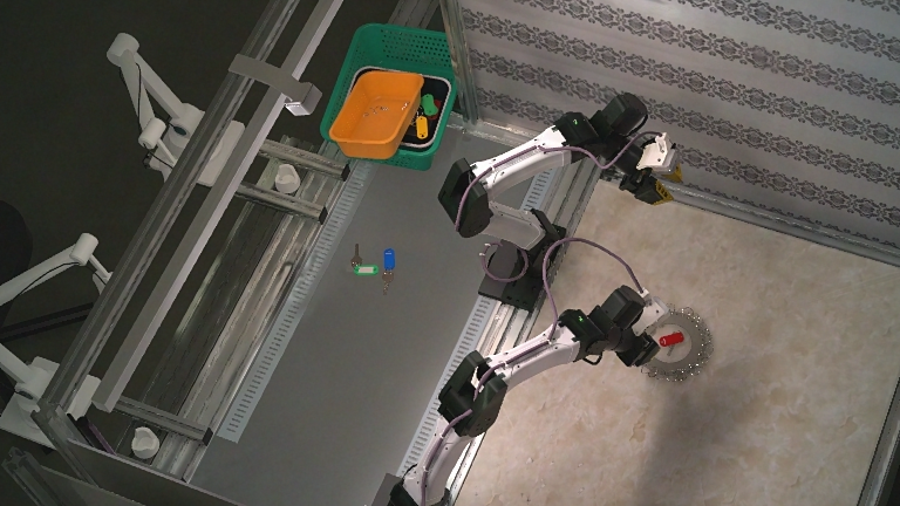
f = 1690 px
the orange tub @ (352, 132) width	0.15 m
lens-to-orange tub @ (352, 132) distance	3.52 m
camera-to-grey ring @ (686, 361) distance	3.29 m
